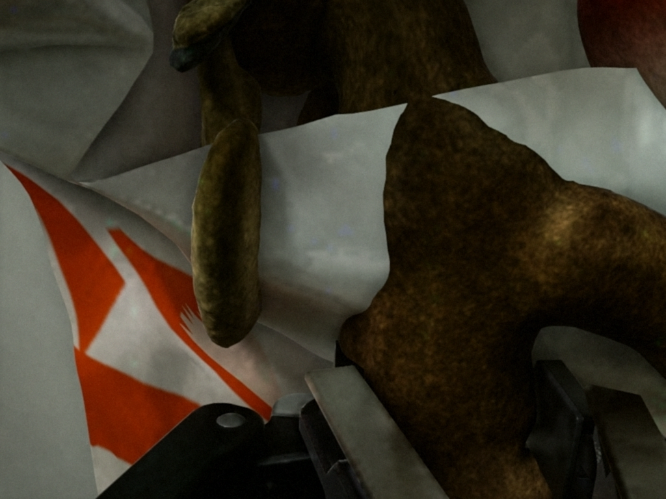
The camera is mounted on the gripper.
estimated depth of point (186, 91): 14.9 cm
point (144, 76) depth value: 14.2 cm
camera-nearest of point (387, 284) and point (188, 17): point (188, 17)
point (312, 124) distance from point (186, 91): 3.9 cm
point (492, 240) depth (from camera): 13.1 cm
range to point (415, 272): 13.5 cm
